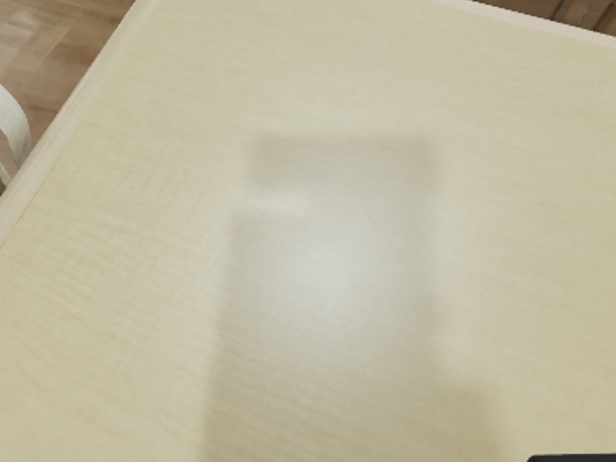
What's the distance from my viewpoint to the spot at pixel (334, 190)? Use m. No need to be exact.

0.34 meters.

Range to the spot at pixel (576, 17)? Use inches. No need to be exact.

26 inches.

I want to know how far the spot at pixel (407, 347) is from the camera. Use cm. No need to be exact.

30 centimeters.

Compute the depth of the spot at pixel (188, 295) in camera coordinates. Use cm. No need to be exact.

30 centimeters.

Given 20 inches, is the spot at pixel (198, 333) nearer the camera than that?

Yes.

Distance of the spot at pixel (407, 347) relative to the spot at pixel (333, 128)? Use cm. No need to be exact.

14 centimeters.

